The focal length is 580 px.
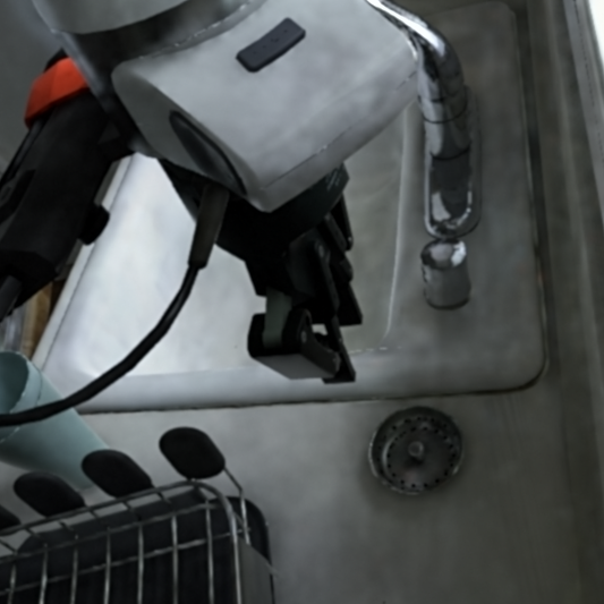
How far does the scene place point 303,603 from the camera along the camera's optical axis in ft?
1.385

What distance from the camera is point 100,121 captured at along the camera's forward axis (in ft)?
0.868

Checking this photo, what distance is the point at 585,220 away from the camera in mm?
486

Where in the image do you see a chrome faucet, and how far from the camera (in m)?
[434, 78], 0.618 m

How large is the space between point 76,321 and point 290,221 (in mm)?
540

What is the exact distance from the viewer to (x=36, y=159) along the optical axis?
0.257m

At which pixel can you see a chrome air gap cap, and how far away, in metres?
(458, 287), 0.542 metres

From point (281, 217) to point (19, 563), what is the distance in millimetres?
449

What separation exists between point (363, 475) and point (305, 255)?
0.263 metres

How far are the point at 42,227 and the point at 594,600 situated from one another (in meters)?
0.400

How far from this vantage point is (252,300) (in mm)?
945

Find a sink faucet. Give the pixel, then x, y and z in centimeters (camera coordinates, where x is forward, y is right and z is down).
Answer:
(458,126), at (65.3, 16.7, -17.6)

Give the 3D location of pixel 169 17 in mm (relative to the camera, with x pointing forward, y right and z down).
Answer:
(188, -38, -79)

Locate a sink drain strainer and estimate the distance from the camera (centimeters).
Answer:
(424,454), 46.6 centimeters

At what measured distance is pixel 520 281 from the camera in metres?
0.545

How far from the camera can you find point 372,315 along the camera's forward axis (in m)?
0.842

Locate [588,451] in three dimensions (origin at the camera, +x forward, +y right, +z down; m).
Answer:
(0.428, 0.223, 0.118)

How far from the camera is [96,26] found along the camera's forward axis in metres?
0.190
